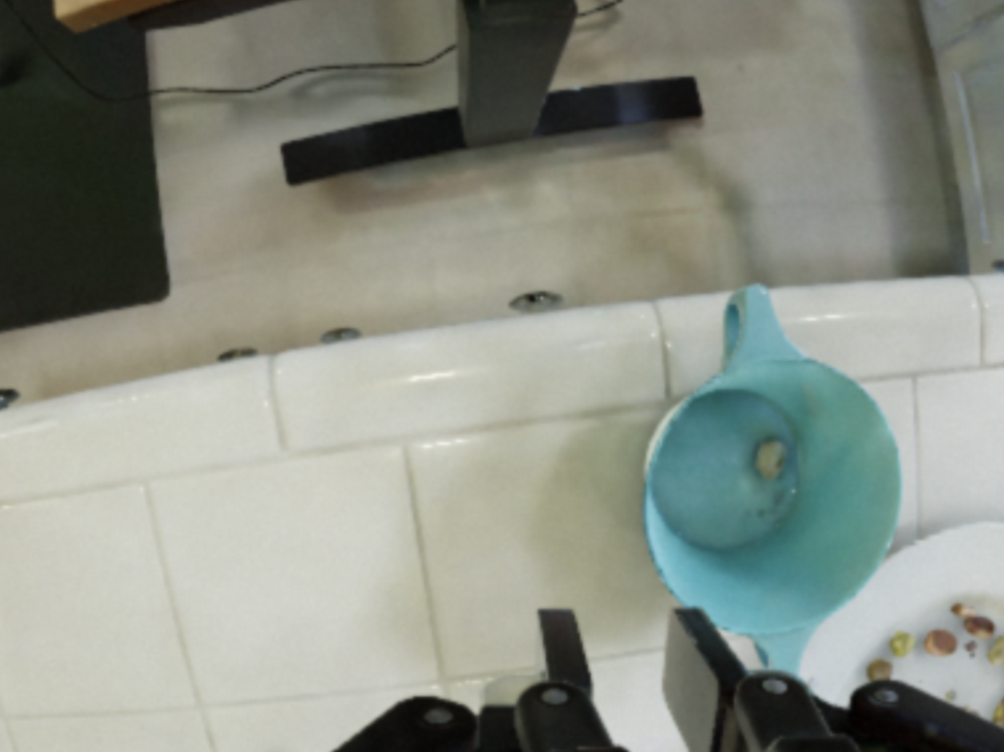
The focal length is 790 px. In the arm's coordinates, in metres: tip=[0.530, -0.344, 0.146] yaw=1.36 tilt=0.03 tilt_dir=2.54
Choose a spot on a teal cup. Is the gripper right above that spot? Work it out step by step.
Teal cup: at (780, 533)
Where the gripper would land: (545, 502)
Error right in the image ≈ 0.097 m
Error up in the image ≈ -0.011 m
Image right, in the arm's axes = (cos(yaw), sin(yaw)) = (cos(1.36), sin(1.36)) = (0.209, 0.978)
Image up, in the arm's axes = (-sin(yaw), cos(yaw)) = (-0.978, 0.209)
Move = error right * image right + error up * image up = 0.097 * (0.209, 0.978) + (-0.011) * (-0.978, 0.209) = (0.031, 0.093) m
Target = tip + move = (0.530, -0.344) + (0.031, 0.093) = (0.561, -0.251) m
Length of the move = sqrt(0.031^2 + 0.093^2) = 0.098 m
Lined up (within 0.02 m)? 0.098 >= 0.02, so no
